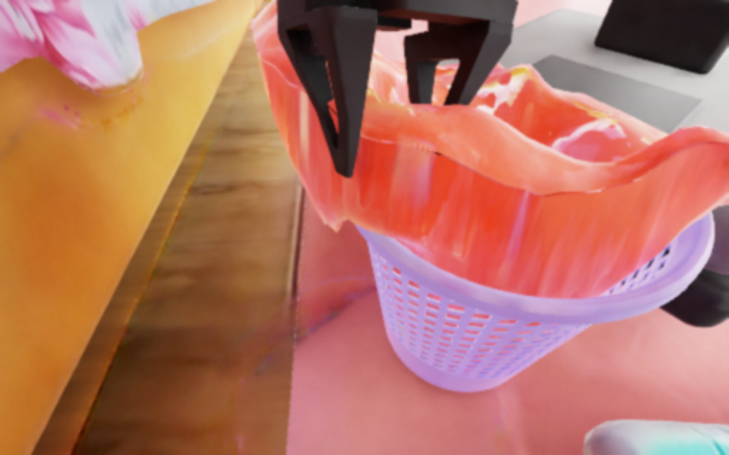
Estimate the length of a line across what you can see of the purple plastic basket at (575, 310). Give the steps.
True size ≈ 20.9 cm
Edge pixels: (381, 309), (672, 299)
Apparent size = √((672 − 381)² + (309 − 299)²) = 291 px
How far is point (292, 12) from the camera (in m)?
0.154
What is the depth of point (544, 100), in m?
0.327
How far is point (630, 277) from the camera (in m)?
0.271
